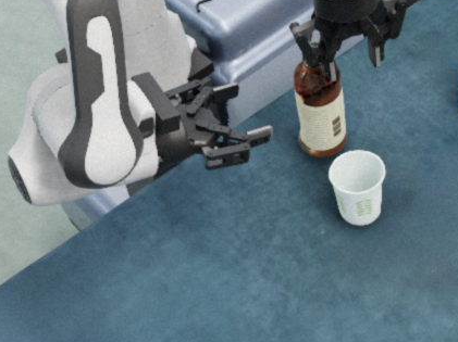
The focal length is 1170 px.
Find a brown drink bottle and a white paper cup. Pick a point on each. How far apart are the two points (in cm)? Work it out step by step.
Brown drink bottle: pixel (319, 98), depth ≈ 154.7 cm
White paper cup: pixel (364, 187), depth ≈ 158.5 cm
Gap across the image ≈ 13.9 cm
Depth gap = 158.5 - 154.7 = 3.8 cm
Straight-line distance = √(gap across the image² + depth gap²) = √(13.9² + 3.8²) = 14.4 cm
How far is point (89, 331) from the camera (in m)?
1.551
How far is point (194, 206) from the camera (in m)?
1.648
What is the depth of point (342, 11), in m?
1.295
